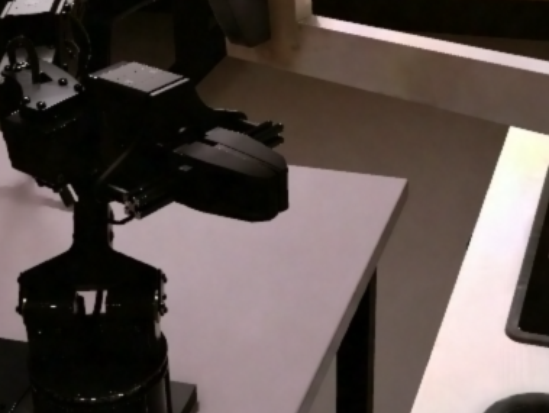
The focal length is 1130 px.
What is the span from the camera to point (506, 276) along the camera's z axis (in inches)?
32.36

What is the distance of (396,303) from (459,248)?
0.689 feet

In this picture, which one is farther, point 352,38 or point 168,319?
point 168,319

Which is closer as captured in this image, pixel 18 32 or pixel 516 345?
pixel 18 32

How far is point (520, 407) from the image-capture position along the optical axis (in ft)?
2.25

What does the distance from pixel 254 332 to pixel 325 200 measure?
0.25 m

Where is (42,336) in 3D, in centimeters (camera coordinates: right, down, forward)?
(-16.1, 9.0, 77.7)

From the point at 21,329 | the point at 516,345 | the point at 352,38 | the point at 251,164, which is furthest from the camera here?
the point at 21,329

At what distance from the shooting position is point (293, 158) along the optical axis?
7.491ft

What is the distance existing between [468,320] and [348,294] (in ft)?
0.84

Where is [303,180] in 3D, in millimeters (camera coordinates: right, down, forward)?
(31, -28, 1224)

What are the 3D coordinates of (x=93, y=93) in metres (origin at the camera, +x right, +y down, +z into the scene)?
(-0.085, -0.053, 0.530)

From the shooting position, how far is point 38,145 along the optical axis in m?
0.53

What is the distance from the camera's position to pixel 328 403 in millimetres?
1585

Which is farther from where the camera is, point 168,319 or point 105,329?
point 168,319

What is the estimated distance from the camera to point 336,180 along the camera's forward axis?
122.2cm

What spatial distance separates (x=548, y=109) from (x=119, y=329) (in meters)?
0.44

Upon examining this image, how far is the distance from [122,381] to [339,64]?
1.255 ft

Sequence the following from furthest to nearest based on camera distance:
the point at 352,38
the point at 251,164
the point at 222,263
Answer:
the point at 222,263 > the point at 251,164 > the point at 352,38

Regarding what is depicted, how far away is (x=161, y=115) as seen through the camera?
0.51 meters

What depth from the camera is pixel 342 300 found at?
3.321 ft

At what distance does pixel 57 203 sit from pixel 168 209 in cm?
12.1

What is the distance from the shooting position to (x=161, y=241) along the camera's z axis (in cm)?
111.2
